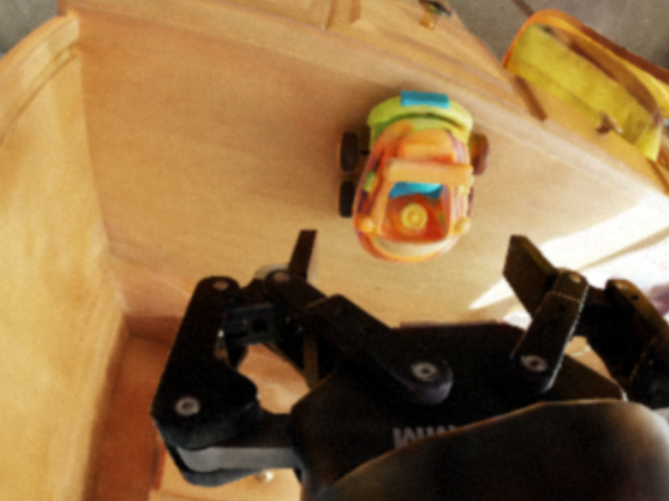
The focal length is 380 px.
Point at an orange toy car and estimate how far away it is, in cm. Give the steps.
Location: (414, 213)
Endpoints: (411, 262), (416, 91)
Span in pixels = sqrt((416 - 411)**2 + (262 - 91)**2) = 171 px
Real span ~ 10.8 cm
Distance from the camera = focal length * real span / span in pixels = 380 * 10.8 / 171 = 24.0 cm
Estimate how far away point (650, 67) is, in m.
0.254
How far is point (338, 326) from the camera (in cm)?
8.8
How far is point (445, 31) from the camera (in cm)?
30.9
